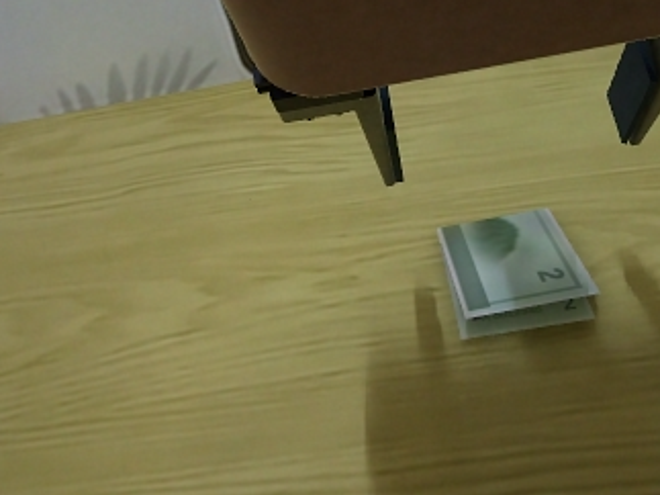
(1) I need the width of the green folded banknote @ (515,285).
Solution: ~0.055 meters
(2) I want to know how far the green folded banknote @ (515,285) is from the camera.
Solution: ~0.294 meters
